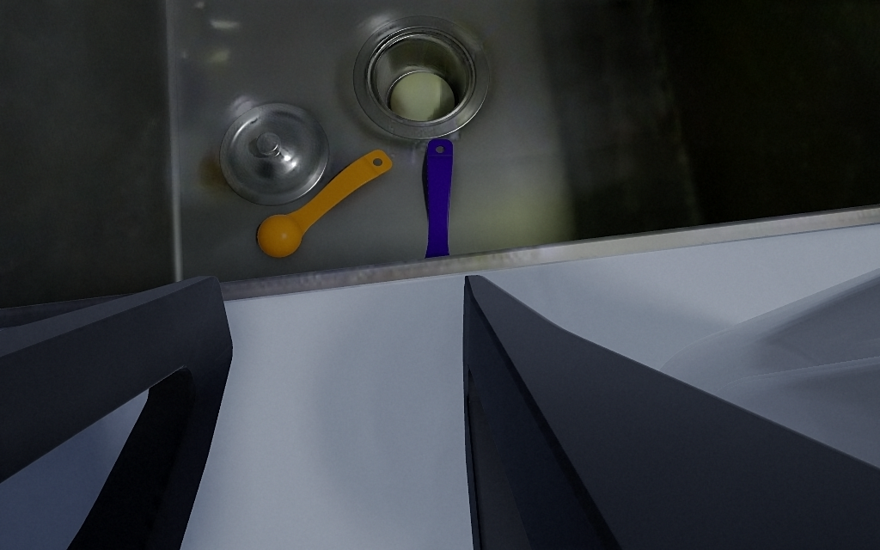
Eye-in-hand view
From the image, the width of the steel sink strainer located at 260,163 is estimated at 0.078 meters.
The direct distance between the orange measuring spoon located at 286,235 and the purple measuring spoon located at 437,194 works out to 0.107 meters.
